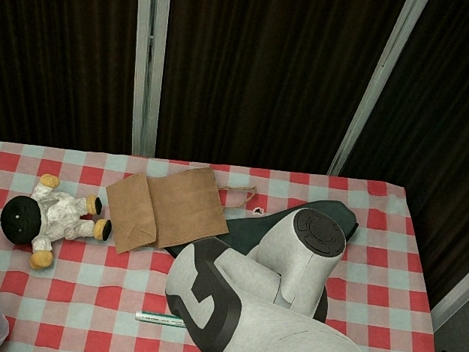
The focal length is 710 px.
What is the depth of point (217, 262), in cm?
76.5
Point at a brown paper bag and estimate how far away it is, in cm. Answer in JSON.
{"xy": [169, 220], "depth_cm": 133.3}
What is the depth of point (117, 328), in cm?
121.4
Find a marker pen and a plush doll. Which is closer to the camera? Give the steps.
Marker pen: pixel (151, 317), depth ≈ 107.3 cm
Plush doll: pixel (20, 215), depth ≈ 121.7 cm
Comparison: 107.3 < 121.7
Closer: marker pen
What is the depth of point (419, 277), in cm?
136.4
